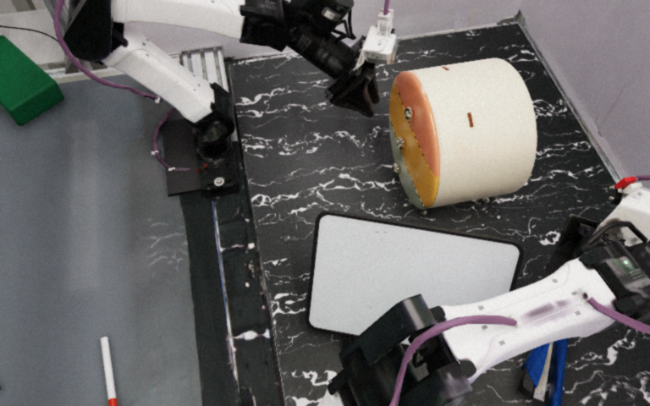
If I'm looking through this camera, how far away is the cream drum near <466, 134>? 829 mm
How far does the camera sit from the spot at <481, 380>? 859 mm
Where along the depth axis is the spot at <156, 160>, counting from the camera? 1075 mm
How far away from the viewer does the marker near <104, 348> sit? 867 mm
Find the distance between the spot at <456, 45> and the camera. 1259 mm
